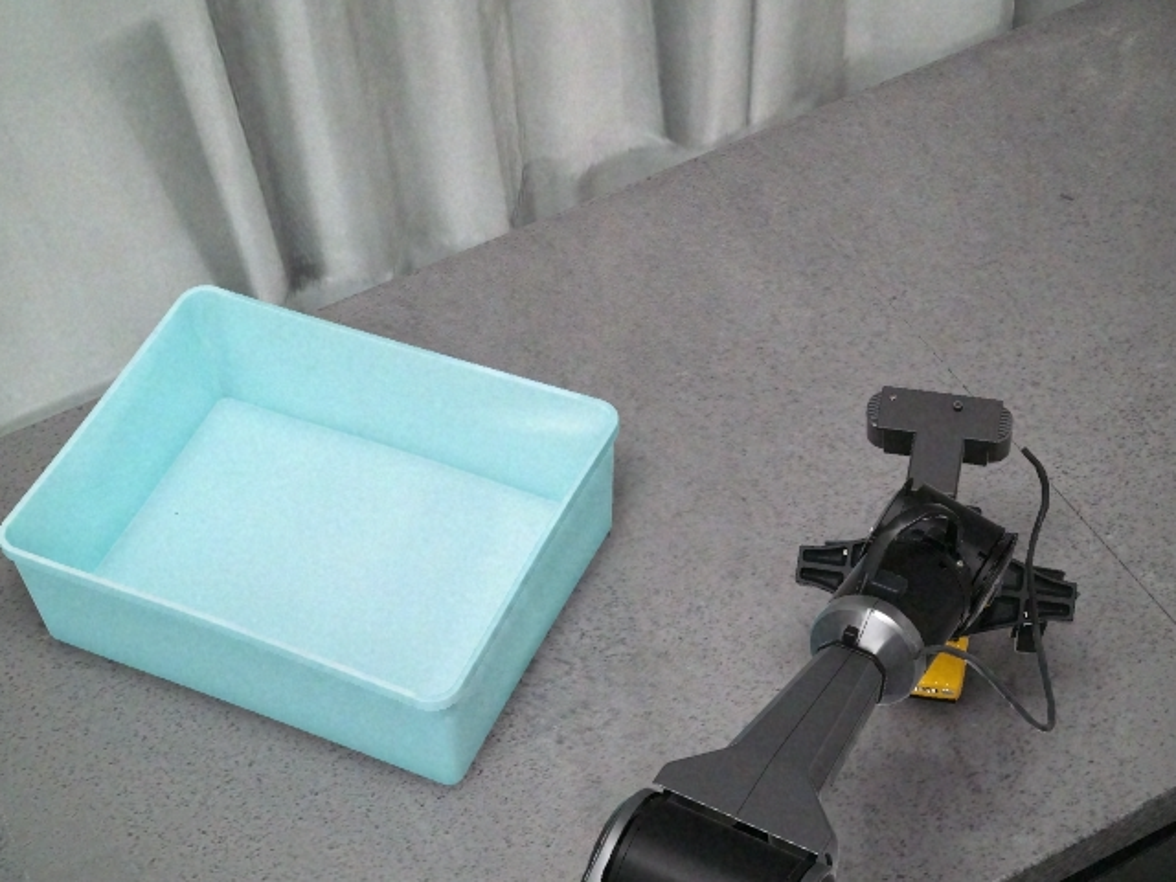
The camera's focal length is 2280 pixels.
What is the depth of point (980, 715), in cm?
136.5
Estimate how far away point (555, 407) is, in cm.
143.1
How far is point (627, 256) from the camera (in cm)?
164.3
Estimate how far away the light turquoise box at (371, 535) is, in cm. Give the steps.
Real size ≈ 32.7 cm
Endpoints: (80, 426), (561, 606)
Apparent size = √((561 - 80)² + (606 - 426)²) = 514 px
Distance = focal length × real size / apparent size = 2280 × 32.7 / 514 = 145.1 cm
